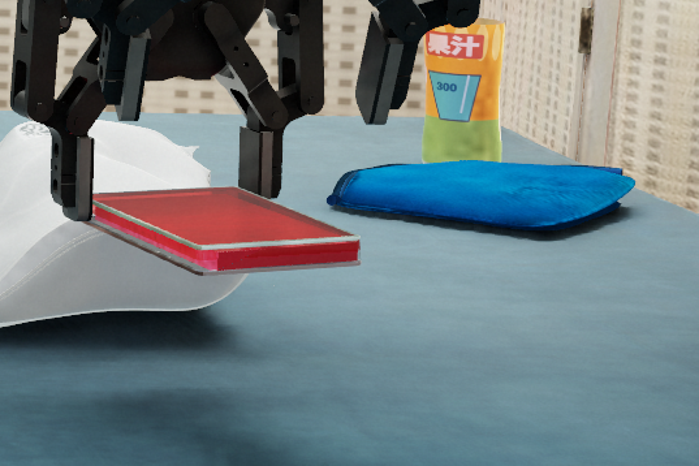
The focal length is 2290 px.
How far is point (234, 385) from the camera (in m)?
1.054
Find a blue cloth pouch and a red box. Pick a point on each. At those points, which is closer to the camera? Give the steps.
Blue cloth pouch: pixel (520, 207), depth ≈ 146.9 cm
Red box: pixel (242, 264), depth ≈ 92.1 cm
Comparison: 92.1 < 146.9
Closer to the camera: red box
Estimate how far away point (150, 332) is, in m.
1.150
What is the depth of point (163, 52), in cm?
100.7
